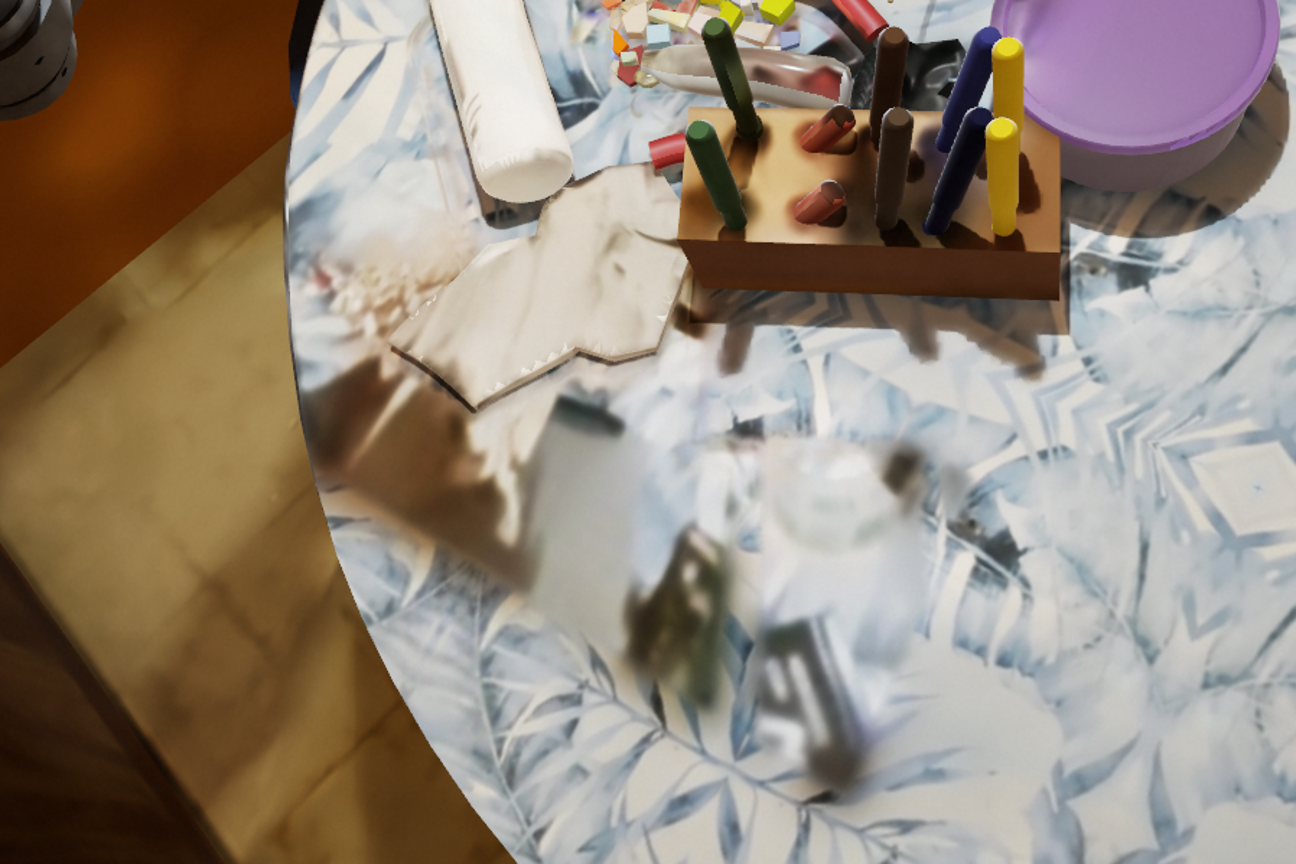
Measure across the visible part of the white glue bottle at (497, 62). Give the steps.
Physical span ≈ 5.6 cm
Endpoints: (448, 77), (538, 50)
Apparent span = sqrt((538 - 448)^2 + (77 - 50)^2) = 94 px
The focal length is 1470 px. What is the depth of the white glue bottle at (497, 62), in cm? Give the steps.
Depth = focal length * physical span / apparent span = 1470 * 5.6 / 94 = 87.6 cm
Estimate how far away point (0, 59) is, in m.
0.588
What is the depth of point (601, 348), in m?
0.840
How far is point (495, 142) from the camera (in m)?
0.847
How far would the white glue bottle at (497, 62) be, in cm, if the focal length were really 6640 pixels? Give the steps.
Depth = focal length * physical span / apparent span = 6640 * 5.6 / 94 = 395.6 cm
